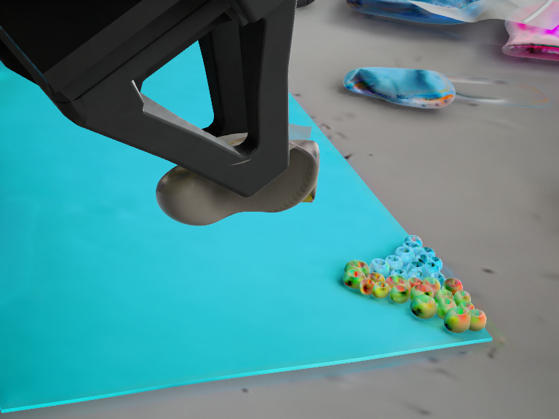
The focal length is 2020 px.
Q1. For this image, determine the depth of the spot at pixel (4,365). Answer in m. Format: JSON
A1. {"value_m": 0.558}

Q2. which is deeper the spot at pixel (399,97) or the spot at pixel (428,267)
Format: JSON
A2. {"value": "spot at pixel (399,97)"}

Q3. Give me the range from the camera to the spot at pixel (32,220). Answer in m. Format: JSON
A3. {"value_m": 0.626}

